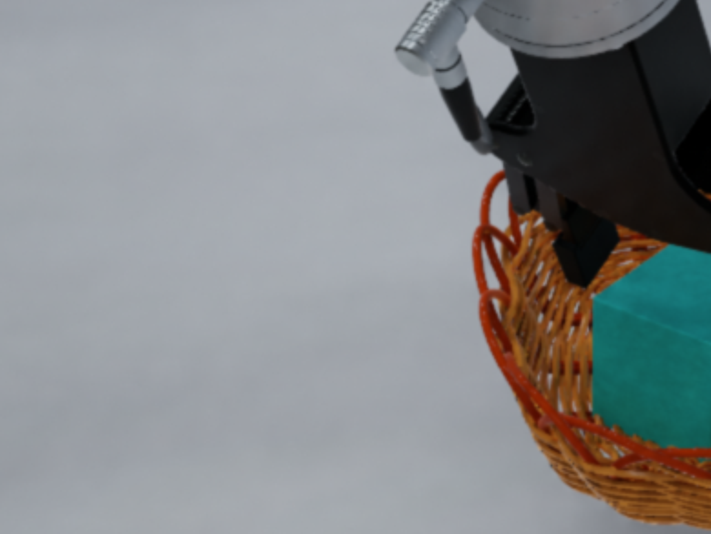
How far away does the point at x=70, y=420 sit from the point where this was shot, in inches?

about 43.5 inches

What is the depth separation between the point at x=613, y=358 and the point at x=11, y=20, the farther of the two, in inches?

about 16.7 inches

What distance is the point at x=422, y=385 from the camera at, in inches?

about 43.8 inches

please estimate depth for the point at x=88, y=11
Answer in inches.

about 53.7 inches

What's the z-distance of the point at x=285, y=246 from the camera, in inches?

about 47.0 inches

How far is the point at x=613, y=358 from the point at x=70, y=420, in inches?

about 9.1 inches

